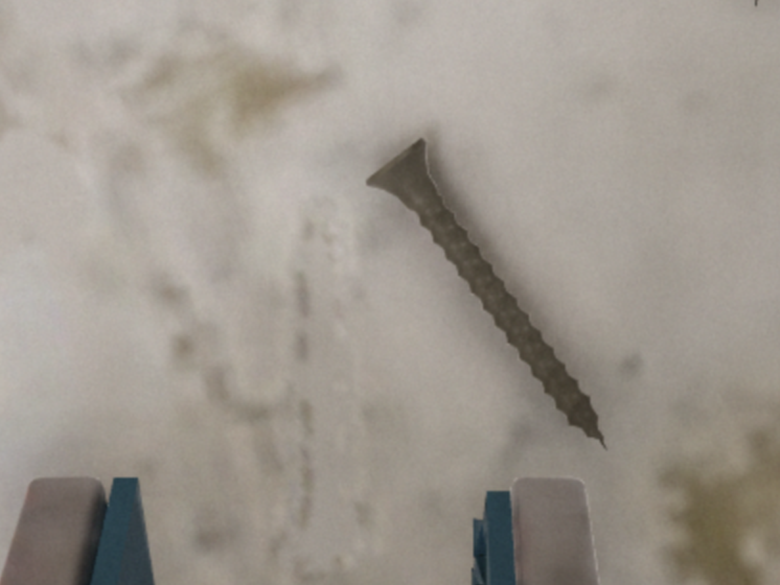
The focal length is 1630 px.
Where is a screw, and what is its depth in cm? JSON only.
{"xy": [409, 175], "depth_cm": 16.8}
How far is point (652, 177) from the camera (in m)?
0.17
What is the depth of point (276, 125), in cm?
17.5
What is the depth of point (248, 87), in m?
0.17
